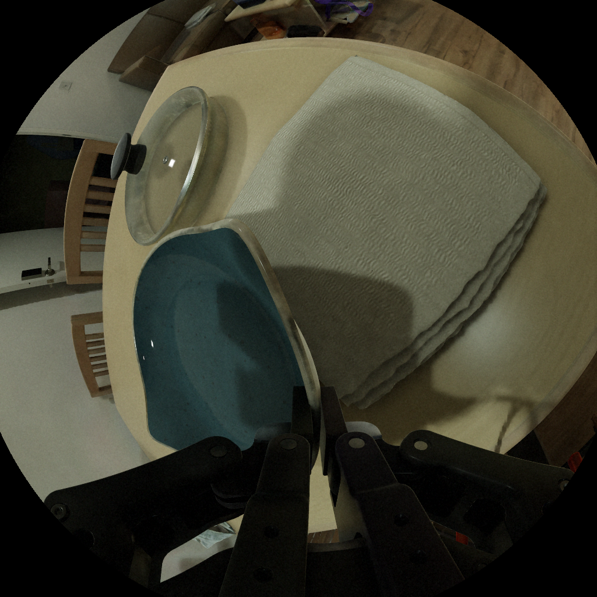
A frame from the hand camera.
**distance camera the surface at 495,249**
9.0 cm

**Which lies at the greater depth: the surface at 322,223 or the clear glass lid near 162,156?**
the clear glass lid near 162,156

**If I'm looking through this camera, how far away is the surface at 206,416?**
15.9 cm

